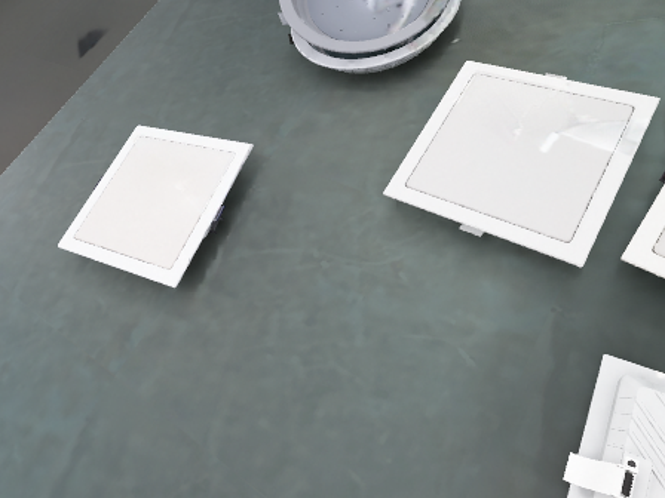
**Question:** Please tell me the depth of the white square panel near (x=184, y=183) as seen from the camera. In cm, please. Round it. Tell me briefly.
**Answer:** The camera is 44 cm from the white square panel near (x=184, y=183).

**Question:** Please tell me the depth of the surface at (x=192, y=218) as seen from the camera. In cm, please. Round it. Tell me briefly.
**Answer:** The camera is 42 cm from the surface at (x=192, y=218).

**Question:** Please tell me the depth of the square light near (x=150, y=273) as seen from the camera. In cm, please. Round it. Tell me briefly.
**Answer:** The camera is 40 cm from the square light near (x=150, y=273).

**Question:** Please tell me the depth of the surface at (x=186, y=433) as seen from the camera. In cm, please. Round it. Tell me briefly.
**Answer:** The camera is 36 cm from the surface at (x=186, y=433).

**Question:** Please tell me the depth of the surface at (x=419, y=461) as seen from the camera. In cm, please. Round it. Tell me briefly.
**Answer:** The camera is 31 cm from the surface at (x=419, y=461).

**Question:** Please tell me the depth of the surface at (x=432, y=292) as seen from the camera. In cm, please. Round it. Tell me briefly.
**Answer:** The camera is 36 cm from the surface at (x=432, y=292).

